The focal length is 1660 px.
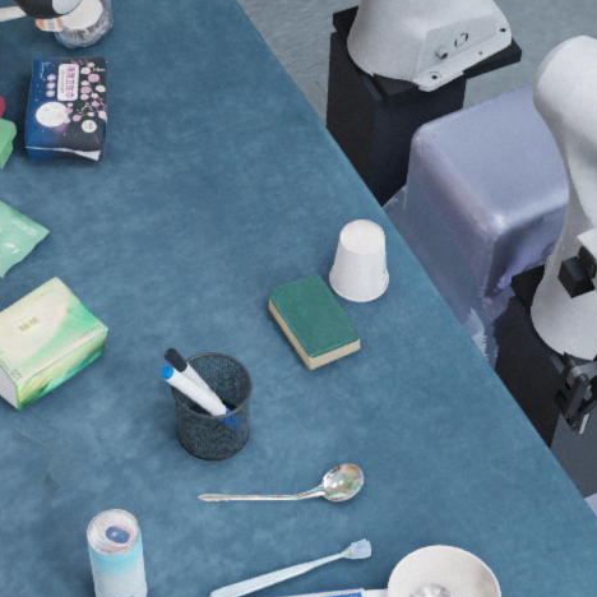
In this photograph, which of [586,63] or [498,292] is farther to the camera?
[498,292]

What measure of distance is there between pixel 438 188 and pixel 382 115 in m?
0.168

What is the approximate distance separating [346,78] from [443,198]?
268 millimetres

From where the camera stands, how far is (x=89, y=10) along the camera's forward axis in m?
2.261

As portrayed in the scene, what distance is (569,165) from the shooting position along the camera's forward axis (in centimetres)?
177.5

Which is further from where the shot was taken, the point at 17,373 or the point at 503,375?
the point at 503,375

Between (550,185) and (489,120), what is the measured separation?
13.0cm

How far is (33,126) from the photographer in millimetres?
2118

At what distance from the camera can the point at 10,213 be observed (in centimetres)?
209.0

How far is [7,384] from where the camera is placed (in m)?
1.895

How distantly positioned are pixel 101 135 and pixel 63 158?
0.208ft

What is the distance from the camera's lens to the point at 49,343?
1901 millimetres

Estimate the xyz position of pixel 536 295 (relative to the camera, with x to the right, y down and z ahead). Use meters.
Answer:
(0.286, -0.004, 2.005)

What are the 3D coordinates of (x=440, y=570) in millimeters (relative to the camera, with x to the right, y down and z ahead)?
(153, 293, 1789)

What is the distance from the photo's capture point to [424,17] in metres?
2.161

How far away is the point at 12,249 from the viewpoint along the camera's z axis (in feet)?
6.747

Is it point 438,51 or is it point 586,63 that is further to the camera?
point 438,51

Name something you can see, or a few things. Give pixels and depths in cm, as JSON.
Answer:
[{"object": "cream bowl", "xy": [459, 578], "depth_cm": 178.7}, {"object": "green tea bag packet", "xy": [8, 228], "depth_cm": 207.3}, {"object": "white paper cup", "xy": [360, 259], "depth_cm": 197.3}, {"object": "light blue drink can", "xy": [123, 572], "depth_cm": 168.7}]
